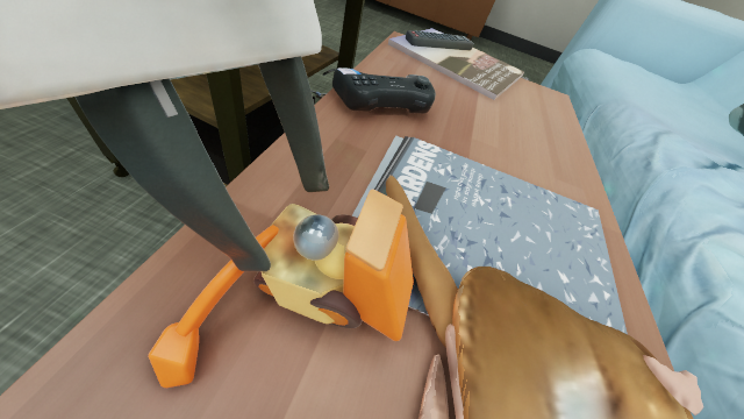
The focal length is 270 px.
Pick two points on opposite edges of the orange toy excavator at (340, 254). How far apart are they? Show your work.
Actual span ≈ 11.1 cm
Edges: (259, 234), (412, 272)
Span in pixels = √((412 - 259)² + (272 - 234)²) = 158 px
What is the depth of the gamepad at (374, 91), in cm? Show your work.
Actual span ≈ 15.1 cm
Edges: (333, 87), (434, 97)
Span in pixels = √((434 - 333)² + (97 - 87)²) = 101 px
Depth = focal length × actual span / span in pixels = 270 × 15.1 / 101 = 40.4 cm
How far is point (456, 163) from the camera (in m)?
0.364
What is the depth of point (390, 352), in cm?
20.2
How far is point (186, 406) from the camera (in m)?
0.160
